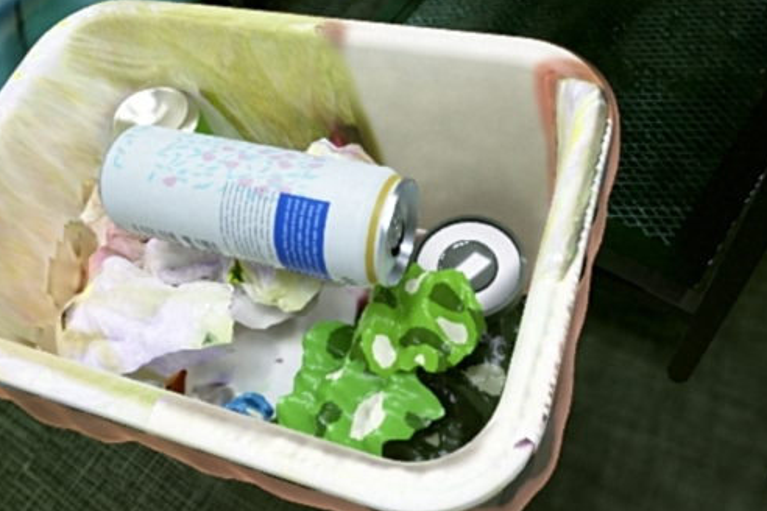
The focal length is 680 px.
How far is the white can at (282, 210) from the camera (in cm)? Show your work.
Physical size ≈ 15.7 cm
Opposite edges: (98, 177), (415, 234)
Apparent size = √((415 − 98)² + (234 − 177)²) = 322 px
Distance from the camera = focal length × physical size ÷ apparent size = 680 × 15.7 ÷ 322 = 33.2 cm
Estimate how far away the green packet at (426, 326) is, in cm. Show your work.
Physical size ≈ 5.8 cm
Opposite edges: (369, 302), (474, 347)
Apparent size = √((474 − 369)² + (347 − 302)²) = 114 px
Distance from the camera = focal length × physical size ÷ apparent size = 680 × 5.8 ÷ 114 = 34.6 cm
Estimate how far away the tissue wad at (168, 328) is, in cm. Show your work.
Physical size ≈ 8.6 cm
Opposite edges: (66, 303), (236, 345)
Apparent size = √((236 − 66)² + (345 − 303)²) = 175 px
Distance from the camera = focal length × physical size ÷ apparent size = 680 × 8.6 ÷ 175 = 33.4 cm
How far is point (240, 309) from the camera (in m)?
0.373
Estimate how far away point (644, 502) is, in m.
0.565
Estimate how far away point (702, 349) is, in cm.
53.2
